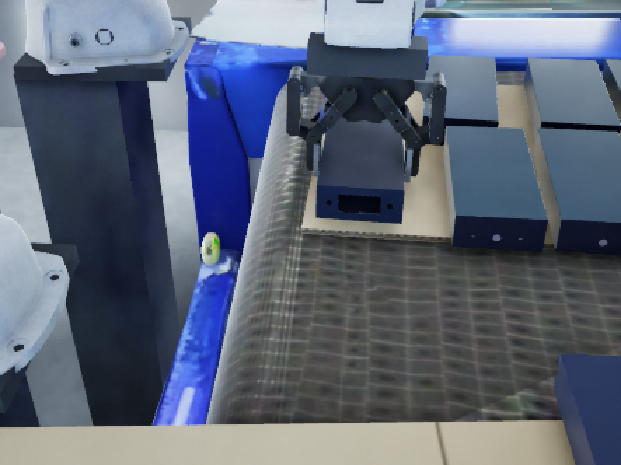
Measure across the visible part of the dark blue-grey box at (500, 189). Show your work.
Actual size ≈ 8.0 cm
Edge pixels: (447, 189), (539, 189)
Size in pixels = 539 − 447 = 92 px
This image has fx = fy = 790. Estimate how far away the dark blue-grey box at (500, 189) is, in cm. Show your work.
Depth = focal length × actual size ÷ size in pixels = 790 × 8.0 ÷ 92 = 68.7 cm
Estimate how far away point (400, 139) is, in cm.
76.9
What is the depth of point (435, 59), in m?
0.939
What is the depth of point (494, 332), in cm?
61.3
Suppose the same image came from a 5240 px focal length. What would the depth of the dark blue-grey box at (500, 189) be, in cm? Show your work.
Depth = focal length × actual size ÷ size in pixels = 5240 × 8.0 ÷ 92 = 455.7 cm
